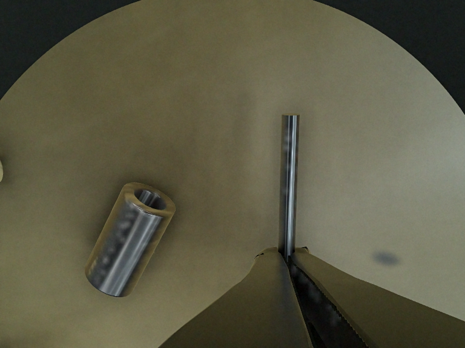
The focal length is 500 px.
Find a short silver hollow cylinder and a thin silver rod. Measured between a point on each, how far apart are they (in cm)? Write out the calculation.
Short silver hollow cylinder: at (129, 260), depth: about 11.2 cm
Thin silver rod: at (284, 209), depth: about 10.5 cm
Difference in the image plane: about 3.6 cm
Depth difference = 11.2 - 10.5 = 0.7 cm
Total distance = sqrt(difference in the image plane^2 + depth difference^2) = sqrt(3.6^2 + 0.7^2) = 3.7 cm
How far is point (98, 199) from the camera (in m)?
0.12
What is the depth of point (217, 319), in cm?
6.0
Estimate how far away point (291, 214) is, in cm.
10.5
